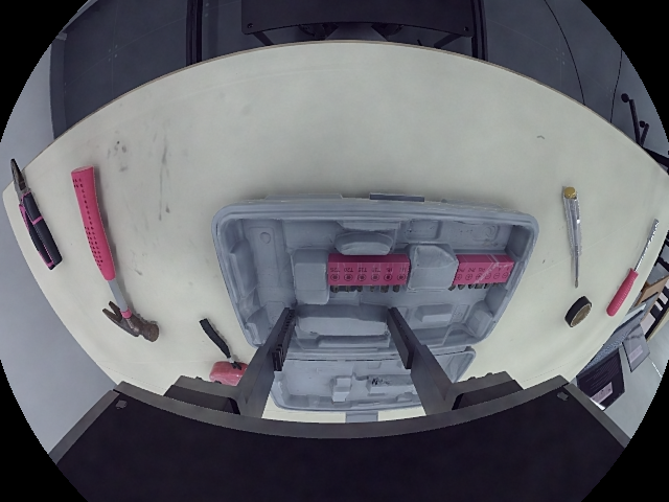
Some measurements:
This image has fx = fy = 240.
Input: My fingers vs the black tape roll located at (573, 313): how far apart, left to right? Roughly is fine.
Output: right by 29 cm
